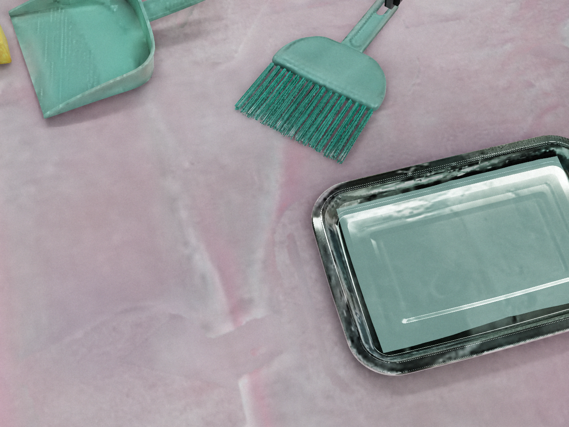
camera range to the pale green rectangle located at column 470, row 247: 91.3 cm
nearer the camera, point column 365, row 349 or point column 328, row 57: point column 365, row 349
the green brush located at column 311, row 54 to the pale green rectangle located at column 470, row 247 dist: 25.7 cm
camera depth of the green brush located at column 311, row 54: 102.7 cm
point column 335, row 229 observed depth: 93.2 cm
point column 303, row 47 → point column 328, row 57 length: 2.7 cm
